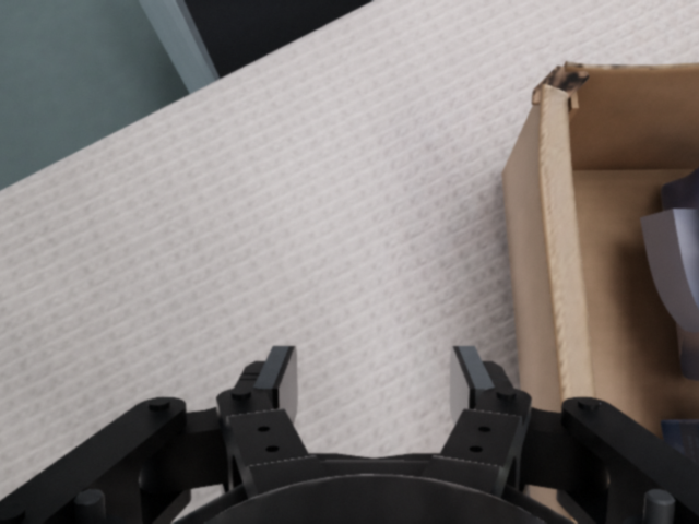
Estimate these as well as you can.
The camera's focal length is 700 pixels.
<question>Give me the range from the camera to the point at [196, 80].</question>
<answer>It's 0.792 m away.</answer>
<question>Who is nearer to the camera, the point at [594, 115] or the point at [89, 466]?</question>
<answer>the point at [89, 466]</answer>
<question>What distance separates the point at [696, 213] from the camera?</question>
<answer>0.300 m from the camera.</answer>
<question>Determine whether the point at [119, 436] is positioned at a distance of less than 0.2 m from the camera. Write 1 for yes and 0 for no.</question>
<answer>1</answer>
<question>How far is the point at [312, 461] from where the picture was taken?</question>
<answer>Close to 0.122 m.</answer>
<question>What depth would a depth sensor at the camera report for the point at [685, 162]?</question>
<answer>0.359 m, roughly.</answer>
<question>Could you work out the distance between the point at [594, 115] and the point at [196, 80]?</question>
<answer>roughly 0.580 m</answer>
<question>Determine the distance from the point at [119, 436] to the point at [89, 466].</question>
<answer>About 0.013 m apart.</answer>
